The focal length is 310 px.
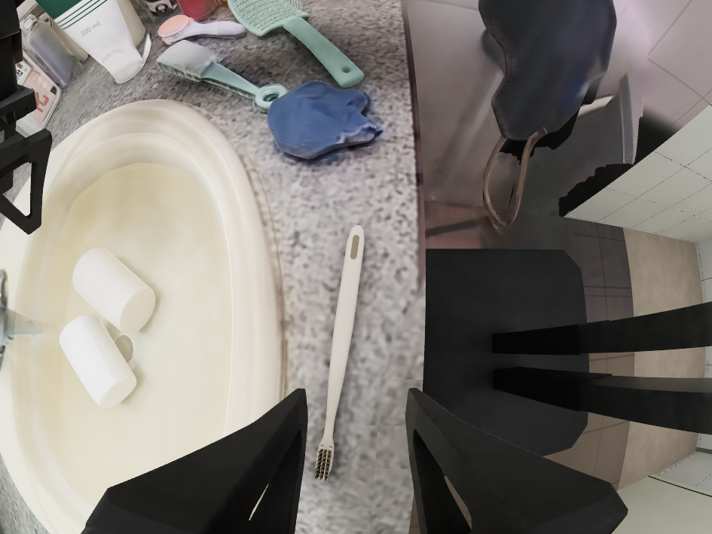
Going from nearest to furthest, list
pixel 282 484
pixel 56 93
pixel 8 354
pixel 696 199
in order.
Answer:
pixel 282 484 → pixel 8 354 → pixel 56 93 → pixel 696 199

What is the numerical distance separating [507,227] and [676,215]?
35.72 inches

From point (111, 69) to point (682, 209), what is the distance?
1.82 meters

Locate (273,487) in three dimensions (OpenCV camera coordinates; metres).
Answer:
(-0.024, 0.064, 0.073)

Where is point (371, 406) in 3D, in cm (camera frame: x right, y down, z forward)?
(1.0, 9.5, 19.9)

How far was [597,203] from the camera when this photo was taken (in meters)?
0.94

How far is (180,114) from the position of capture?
248mm

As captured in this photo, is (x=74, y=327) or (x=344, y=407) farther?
(x=74, y=327)

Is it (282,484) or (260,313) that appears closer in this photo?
(282,484)

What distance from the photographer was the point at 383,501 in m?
0.18

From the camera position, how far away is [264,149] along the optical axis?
0.25 meters

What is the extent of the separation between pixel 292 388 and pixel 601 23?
22.83 inches

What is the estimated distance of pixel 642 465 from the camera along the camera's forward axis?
820 mm

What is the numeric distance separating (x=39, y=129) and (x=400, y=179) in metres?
0.54

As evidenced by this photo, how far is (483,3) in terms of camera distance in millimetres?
281

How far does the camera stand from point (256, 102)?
24.7cm

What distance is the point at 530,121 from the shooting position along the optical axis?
0.49m

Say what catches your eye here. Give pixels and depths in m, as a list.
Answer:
- cream sink (84, 163): 0.271 m
- grey bottle (65, 62): 0.259 m
- lotion tube (102, 35): 0.203 m
- white cup (77, 349): 0.231 m
- blue cloth (290, 121): 0.216 m
- white toothbrush (336, 379): 0.195 m
